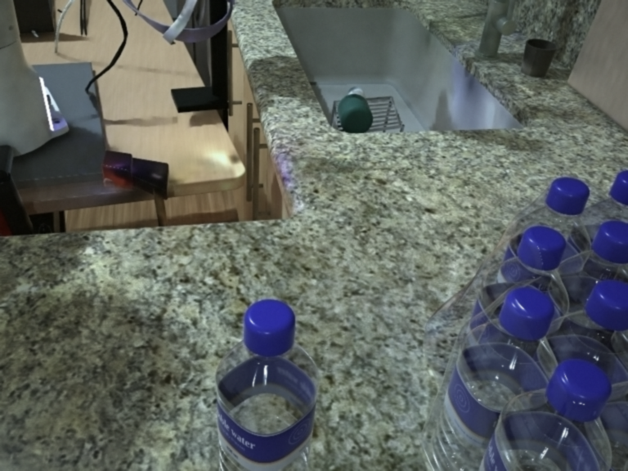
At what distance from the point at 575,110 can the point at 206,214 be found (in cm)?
141.0

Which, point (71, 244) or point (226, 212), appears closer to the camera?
point (71, 244)

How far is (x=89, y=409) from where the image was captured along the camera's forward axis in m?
0.515

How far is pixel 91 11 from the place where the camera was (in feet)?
4.506

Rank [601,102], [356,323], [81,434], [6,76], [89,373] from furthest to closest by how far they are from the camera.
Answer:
[601,102]
[6,76]
[356,323]
[89,373]
[81,434]

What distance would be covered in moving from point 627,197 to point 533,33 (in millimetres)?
921

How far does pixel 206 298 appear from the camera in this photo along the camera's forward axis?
62.9cm

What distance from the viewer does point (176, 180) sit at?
0.854m

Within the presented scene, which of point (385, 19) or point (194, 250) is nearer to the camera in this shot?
point (194, 250)

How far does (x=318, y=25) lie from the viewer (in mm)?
1503

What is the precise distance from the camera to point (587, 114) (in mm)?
1049

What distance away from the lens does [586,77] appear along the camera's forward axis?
1.091m

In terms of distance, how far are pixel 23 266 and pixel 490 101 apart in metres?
0.852

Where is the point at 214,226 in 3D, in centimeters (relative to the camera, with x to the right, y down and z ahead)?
(-11.7, -1.1, 72.8)

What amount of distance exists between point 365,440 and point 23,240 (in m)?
0.435

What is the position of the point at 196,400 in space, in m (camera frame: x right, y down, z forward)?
(-0.101, 0.141, 0.530)

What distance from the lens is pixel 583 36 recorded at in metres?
1.164
